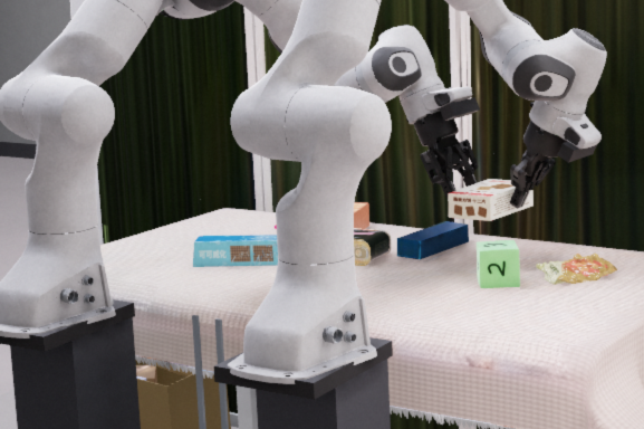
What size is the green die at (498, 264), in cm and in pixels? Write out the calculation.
Physical span ≈ 7.4 cm
Edges: (476, 264), (519, 264)
Span in pixels = 519 − 476 = 43 px
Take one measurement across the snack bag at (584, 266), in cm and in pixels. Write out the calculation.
Physical span ≈ 11.7 cm
Edges: (544, 273), (610, 263)
Span in pixels = √((610 − 544)² + (273 − 263)²) = 67 px
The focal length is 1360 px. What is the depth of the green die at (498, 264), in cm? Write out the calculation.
Distance from the camera = focal length × physical span ÷ span in pixels = 1360 × 7.4 ÷ 43 = 234.0 cm
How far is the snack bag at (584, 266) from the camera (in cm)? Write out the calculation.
Distance from the camera = focal length × physical span ÷ span in pixels = 1360 × 11.7 ÷ 67 = 237.5 cm
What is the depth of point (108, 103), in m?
2.11
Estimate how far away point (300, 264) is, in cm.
191.0
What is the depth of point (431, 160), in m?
2.50
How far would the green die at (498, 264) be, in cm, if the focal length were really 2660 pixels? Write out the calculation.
Distance from the camera = focal length × physical span ÷ span in pixels = 2660 × 7.4 ÷ 43 = 457.8 cm
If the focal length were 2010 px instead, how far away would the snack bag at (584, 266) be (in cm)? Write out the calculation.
Distance from the camera = focal length × physical span ÷ span in pixels = 2010 × 11.7 ÷ 67 = 351.0 cm
